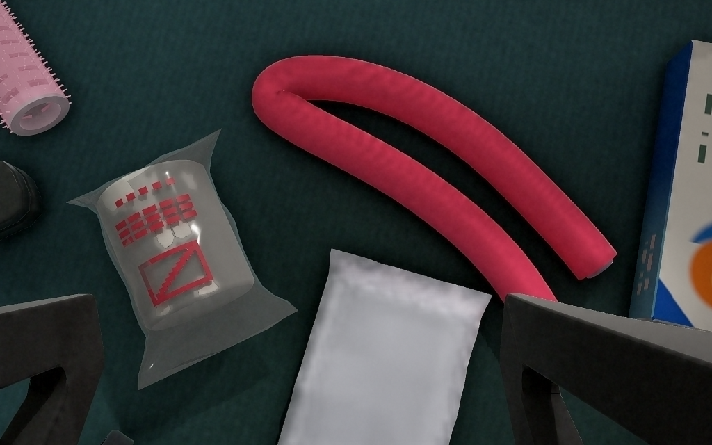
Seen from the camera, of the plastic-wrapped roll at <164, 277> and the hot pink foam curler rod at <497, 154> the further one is the hot pink foam curler rod.
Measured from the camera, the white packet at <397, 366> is 19.8 cm away.
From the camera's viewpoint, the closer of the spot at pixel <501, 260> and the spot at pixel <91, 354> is the spot at pixel <91, 354>.
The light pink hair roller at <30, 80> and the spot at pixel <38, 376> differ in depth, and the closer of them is the spot at pixel <38, 376>.
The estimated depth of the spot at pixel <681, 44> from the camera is 23.3 cm.
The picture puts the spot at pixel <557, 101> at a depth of 22.9 cm.
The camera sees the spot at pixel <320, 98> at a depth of 22.1 cm.
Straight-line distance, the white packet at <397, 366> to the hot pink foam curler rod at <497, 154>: 7.4 cm.
